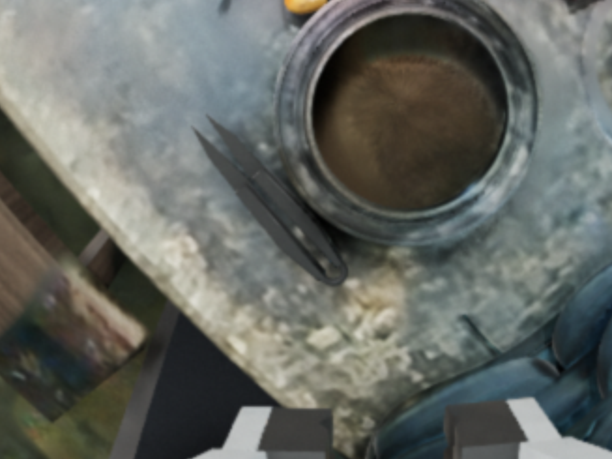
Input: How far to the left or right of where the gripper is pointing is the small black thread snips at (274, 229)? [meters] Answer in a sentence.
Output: Laterally, the small black thread snips at (274, 229) lies away from the gripper tips by 0.047 meters left.
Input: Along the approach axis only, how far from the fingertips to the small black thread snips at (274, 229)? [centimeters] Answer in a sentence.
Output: The small black thread snips at (274, 229) lies ahead of the gripper tips, along the gripper axis, by 17.1 centimeters.
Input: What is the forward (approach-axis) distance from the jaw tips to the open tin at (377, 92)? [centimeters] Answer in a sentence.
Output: The approach-axis offset between the TCP and the open tin at (377, 92) is 16.3 centimeters.
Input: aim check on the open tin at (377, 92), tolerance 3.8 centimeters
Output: Nope.
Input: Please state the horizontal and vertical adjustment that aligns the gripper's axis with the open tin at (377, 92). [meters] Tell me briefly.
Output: You'd move 0.001 meters right and 0.076 meters up.
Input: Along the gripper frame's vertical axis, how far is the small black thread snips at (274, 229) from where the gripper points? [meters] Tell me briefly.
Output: You'd move 0.014 meters up.
